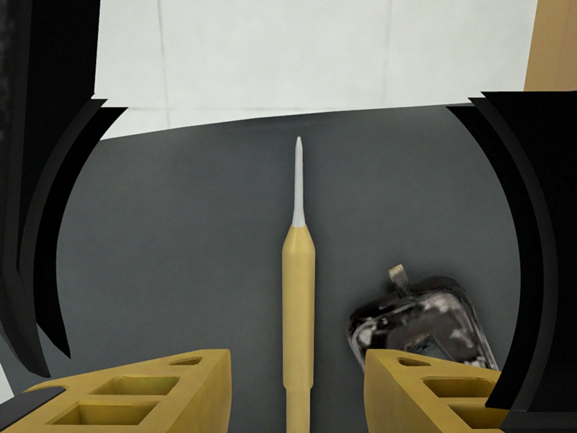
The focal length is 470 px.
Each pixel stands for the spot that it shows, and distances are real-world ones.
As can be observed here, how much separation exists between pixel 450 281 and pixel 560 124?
0.127m

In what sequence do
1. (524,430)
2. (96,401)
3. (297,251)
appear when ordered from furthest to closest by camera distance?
1. (297,251)
2. (96,401)
3. (524,430)

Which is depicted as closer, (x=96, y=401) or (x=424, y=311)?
(x=96, y=401)

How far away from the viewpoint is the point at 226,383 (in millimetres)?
95

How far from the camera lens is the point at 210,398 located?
0.079 m

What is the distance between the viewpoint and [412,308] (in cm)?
13.8

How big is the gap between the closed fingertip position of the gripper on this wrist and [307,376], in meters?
0.048

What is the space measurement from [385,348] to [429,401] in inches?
3.17

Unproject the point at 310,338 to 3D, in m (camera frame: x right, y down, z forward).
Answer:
(0.007, 0.037, 0.141)

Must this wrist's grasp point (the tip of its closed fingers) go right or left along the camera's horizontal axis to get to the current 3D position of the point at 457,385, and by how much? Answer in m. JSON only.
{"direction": "right", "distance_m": 0.026}

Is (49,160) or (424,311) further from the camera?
(424,311)

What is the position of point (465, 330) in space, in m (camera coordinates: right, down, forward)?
(0.053, 0.034, 0.141)

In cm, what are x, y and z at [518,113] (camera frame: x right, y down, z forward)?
(0.8, -0.4, 1.6)

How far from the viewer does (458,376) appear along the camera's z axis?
76mm

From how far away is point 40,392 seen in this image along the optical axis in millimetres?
68

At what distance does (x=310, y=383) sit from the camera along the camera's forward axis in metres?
0.146

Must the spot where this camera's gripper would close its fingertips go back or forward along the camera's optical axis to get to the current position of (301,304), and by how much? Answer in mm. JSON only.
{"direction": "forward", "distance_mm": 36}

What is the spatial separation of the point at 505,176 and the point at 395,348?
0.135 meters

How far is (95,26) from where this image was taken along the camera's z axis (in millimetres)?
16

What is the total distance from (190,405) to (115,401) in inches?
0.40

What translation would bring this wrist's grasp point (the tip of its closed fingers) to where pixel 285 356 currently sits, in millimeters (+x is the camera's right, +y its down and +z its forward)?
(-2, 10, 44)

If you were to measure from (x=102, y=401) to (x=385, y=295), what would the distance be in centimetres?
9.6

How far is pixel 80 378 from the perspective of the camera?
75mm

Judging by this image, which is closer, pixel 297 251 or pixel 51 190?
pixel 51 190

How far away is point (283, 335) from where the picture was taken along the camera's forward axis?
0.142 meters

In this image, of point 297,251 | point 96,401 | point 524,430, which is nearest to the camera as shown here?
point 524,430
